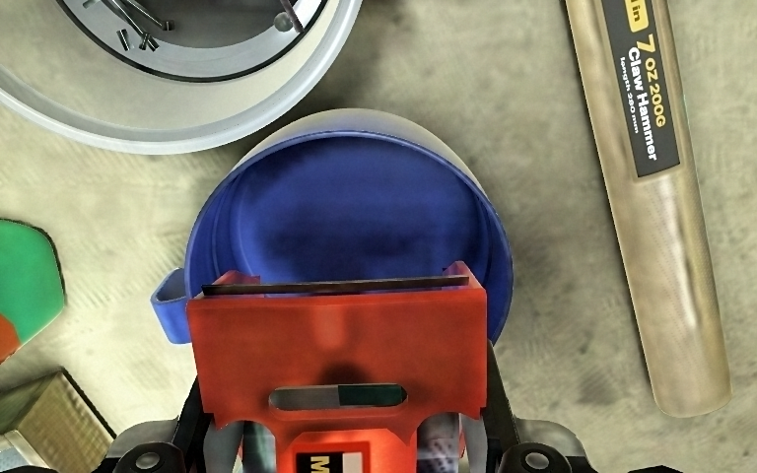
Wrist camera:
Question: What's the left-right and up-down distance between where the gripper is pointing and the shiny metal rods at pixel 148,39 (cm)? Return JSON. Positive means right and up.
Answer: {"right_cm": -7.1, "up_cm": 6.6}

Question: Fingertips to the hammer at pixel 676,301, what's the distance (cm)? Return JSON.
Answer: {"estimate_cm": 14.2}

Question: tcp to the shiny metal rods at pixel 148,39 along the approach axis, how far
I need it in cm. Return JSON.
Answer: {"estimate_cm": 9.0}

